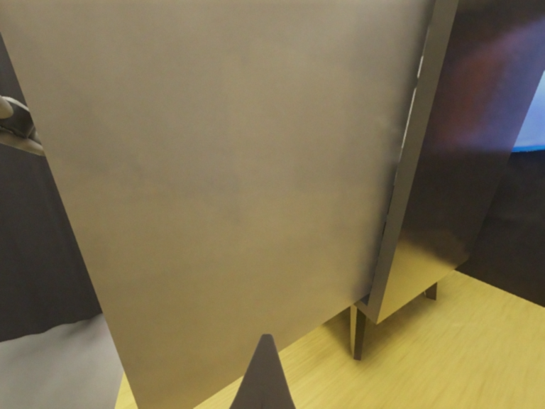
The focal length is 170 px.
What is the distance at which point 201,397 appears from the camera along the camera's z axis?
130 millimetres

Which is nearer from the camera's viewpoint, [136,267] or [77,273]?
[136,267]

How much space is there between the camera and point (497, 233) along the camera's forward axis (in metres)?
0.463

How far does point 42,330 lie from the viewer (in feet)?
3.314

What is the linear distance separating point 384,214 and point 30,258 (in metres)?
1.660

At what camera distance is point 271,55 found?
92 mm

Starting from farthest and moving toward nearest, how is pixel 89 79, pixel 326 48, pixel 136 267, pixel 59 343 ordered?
pixel 59 343
pixel 326 48
pixel 136 267
pixel 89 79

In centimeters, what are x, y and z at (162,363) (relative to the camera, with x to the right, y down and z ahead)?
(-7.0, 10.1, 10.7)

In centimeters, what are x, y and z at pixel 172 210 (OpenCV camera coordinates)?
(-5.2, 0.3, 8.7)

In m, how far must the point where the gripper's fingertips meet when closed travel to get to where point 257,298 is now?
0.060

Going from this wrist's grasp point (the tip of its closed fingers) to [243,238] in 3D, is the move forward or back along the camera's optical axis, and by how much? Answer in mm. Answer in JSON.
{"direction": "forward", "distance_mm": 38}

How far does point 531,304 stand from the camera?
0.382 metres

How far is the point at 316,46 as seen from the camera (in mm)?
103

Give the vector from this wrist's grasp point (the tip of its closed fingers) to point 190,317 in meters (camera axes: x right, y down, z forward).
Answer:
(-0.051, 0.010, 0.033)

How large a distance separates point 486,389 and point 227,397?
0.367 m

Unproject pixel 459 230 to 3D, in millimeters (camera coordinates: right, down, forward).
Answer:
(301, 42, 269)

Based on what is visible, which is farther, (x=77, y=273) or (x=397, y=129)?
(x=77, y=273)

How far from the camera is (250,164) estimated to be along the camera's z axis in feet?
0.335

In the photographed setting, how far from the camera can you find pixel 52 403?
2.395 ft

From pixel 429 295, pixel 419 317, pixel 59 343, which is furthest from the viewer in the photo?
pixel 59 343

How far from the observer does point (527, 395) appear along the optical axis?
233 mm

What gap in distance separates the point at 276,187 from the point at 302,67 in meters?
0.075

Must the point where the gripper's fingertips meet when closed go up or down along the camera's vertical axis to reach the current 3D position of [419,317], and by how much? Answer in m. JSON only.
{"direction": "down", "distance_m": 0.170}

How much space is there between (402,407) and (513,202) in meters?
0.592

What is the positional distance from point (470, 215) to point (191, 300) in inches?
16.29

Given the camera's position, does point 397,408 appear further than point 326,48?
Yes

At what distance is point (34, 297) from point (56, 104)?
1.680 m
